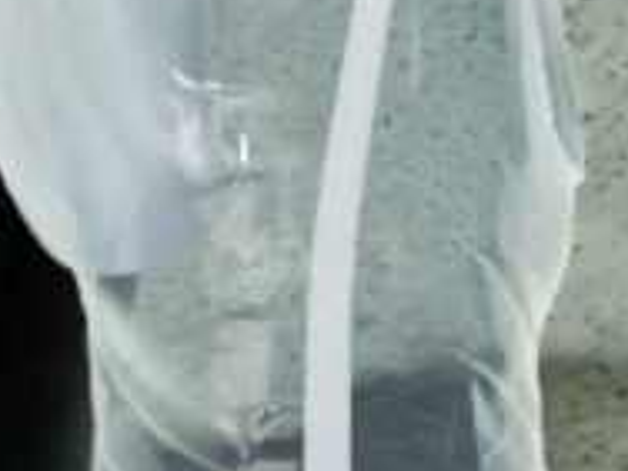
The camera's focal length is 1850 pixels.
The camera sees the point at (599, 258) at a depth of 0.452 m.
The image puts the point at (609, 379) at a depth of 0.494 m.
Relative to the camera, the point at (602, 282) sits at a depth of 0.460 m.
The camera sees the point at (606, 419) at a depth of 0.509 m.
